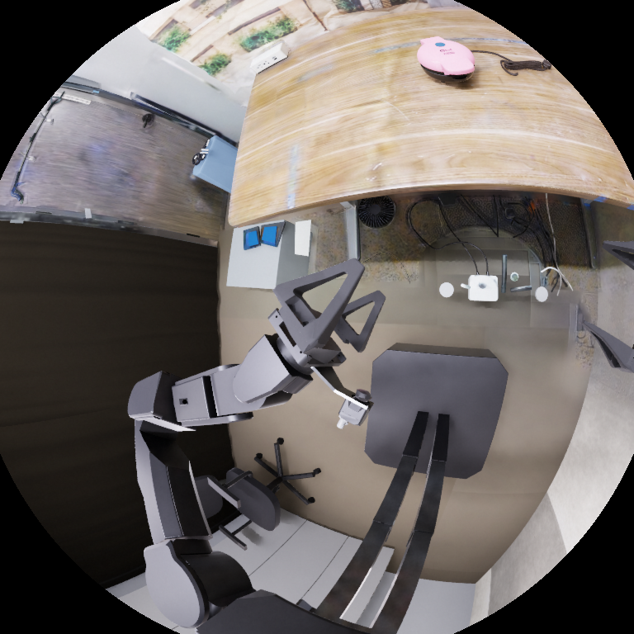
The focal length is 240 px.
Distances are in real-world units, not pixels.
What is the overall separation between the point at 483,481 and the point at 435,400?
78.7cm

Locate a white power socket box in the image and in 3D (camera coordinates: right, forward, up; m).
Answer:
[270,58], at (-0.161, 0.457, 0.896)

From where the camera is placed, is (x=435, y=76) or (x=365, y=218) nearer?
(x=435, y=76)

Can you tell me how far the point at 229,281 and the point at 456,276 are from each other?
130.4cm

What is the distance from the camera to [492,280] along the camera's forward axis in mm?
673

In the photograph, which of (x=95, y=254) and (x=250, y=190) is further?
(x=95, y=254)

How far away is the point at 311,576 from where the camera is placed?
935 millimetres

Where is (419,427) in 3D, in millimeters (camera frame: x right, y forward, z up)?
(390, 778, -418)

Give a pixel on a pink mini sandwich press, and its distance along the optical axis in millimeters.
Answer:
[430, 72], 251 millimeters

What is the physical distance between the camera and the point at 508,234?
0.871m

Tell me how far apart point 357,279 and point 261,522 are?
1845 mm

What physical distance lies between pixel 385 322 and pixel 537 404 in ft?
3.257

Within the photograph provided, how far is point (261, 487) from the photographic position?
3.879ft

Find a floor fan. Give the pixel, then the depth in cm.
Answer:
(384, 207), 111.8 cm

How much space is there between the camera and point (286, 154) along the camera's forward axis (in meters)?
0.471

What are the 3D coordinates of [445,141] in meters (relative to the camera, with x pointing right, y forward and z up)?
(0.228, 0.297, 0.311)

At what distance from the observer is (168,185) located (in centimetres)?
143.4

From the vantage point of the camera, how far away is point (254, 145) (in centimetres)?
52.6

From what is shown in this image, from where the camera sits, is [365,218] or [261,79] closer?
[261,79]

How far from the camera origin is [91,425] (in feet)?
2.972
